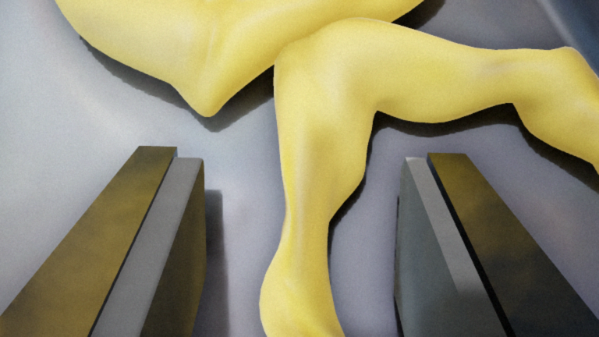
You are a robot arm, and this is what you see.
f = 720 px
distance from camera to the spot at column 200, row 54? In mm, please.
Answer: Around 78 mm
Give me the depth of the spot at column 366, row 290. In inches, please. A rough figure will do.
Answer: Around 3 in
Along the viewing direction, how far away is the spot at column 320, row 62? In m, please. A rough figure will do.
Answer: Around 0.08 m
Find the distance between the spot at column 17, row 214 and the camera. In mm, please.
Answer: Around 85 mm
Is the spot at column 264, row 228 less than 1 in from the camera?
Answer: Nope
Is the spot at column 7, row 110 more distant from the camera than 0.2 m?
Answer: Nope
